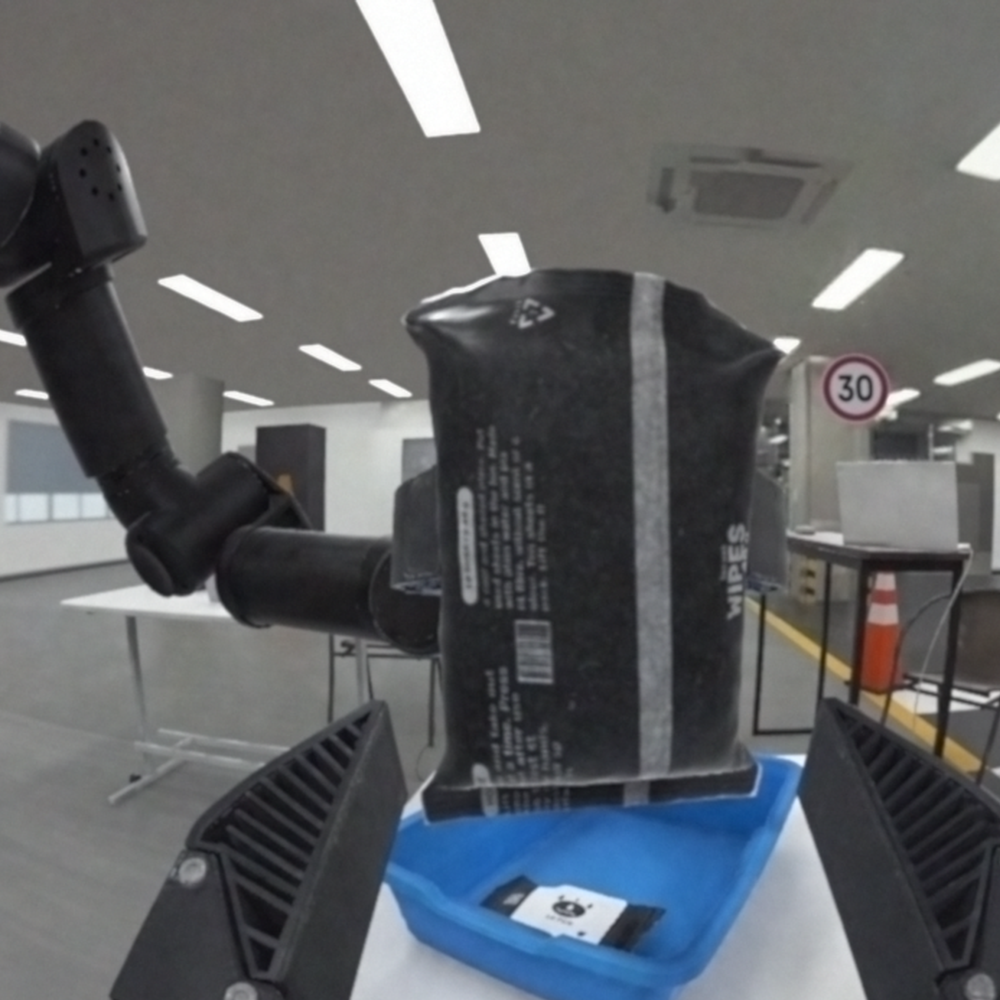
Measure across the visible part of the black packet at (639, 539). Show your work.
Physical size ≈ 6.3 cm
Opposite edges: (438, 547), (748, 535)
Size in the image = √((748 - 438)² + (547 - 535)²) = 310 px
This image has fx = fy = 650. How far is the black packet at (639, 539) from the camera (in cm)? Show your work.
Distance from the camera = focal length × physical size / size in the image = 650 × 6.3 / 310 = 13.2 cm
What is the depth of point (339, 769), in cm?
9.8
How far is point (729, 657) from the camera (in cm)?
13.1
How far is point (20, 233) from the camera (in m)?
0.288
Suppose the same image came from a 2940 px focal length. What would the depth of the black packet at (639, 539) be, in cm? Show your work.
Distance from the camera = focal length × physical size / size in the image = 2940 × 6.3 / 310 = 59.7 cm
